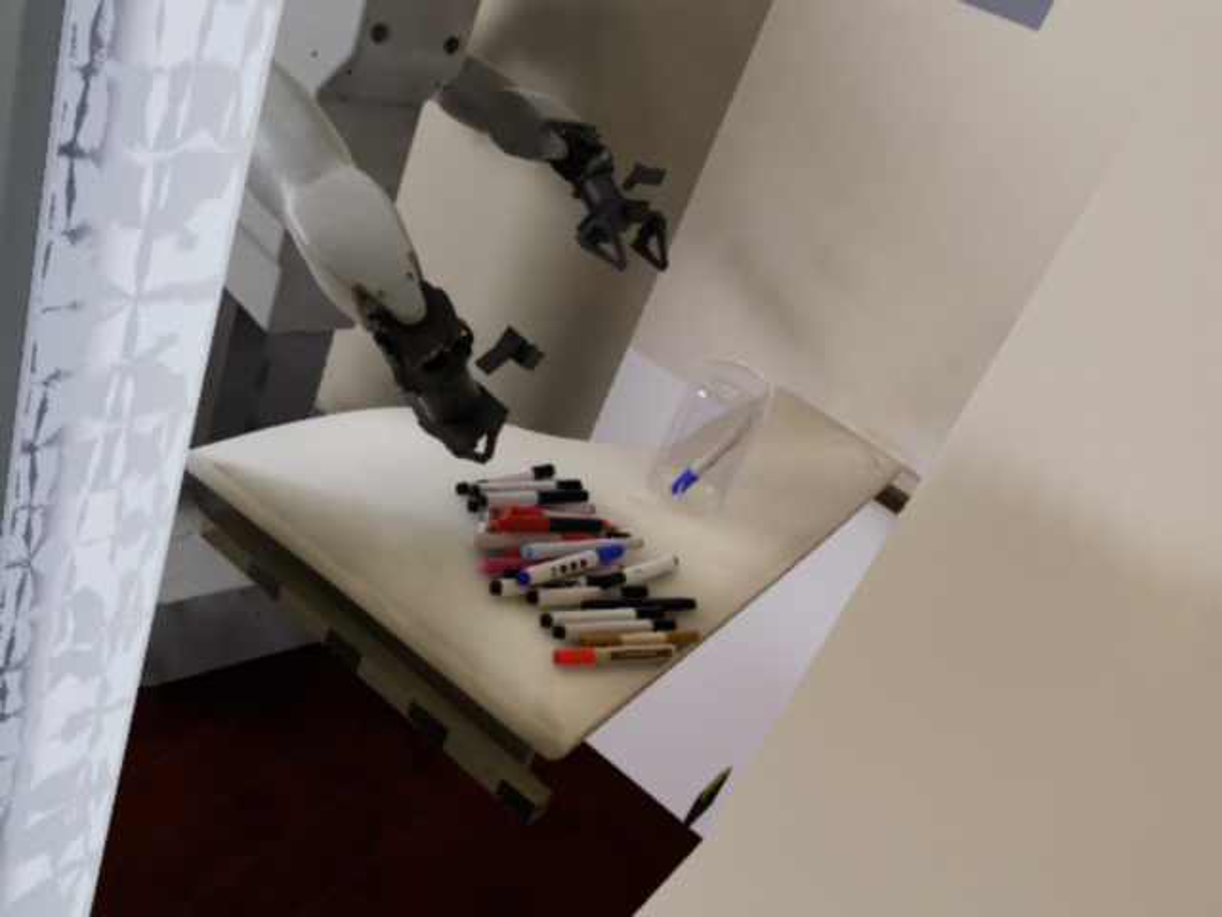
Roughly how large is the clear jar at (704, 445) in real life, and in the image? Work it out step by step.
Real size ~ 19.5 cm
Endpoints: (672, 509), (745, 365)
Size in pixels = sqrt((745 - 672)**2 + (509 - 365)**2) = 161 px
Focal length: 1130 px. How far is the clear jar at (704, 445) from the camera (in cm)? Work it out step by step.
Depth = focal length * real size / size in pixels = 1130 * 19.5 / 161 = 136.9 cm
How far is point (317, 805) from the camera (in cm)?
190.3
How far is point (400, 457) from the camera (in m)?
1.246
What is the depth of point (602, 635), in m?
1.102
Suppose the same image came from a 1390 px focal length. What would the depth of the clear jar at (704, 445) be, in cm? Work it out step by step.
Depth = focal length * real size / size in pixels = 1390 * 19.5 / 161 = 168.4 cm
